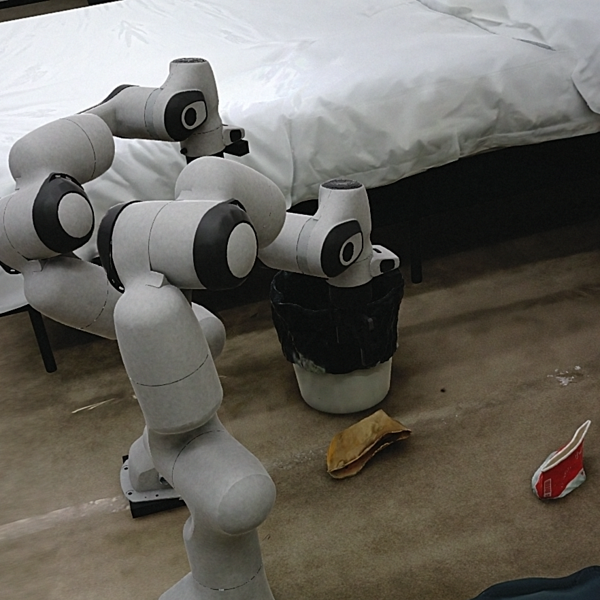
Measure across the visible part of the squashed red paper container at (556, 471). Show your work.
Real span ≈ 7.3 cm
Edges: (556, 451), (584, 480)
Apparent span = √((584 − 556)² + (480 − 451)²) = 40 px
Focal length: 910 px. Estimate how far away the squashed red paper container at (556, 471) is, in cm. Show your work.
Distance from the camera = focal length × real span ÷ apparent span = 910 × 7.3 ÷ 40 = 166.1 cm
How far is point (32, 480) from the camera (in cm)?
188.3
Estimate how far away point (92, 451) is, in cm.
194.0
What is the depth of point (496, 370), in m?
1.992
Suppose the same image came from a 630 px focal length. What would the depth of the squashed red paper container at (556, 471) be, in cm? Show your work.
Distance from the camera = focal length × real span ÷ apparent span = 630 × 7.3 ÷ 40 = 115.0 cm
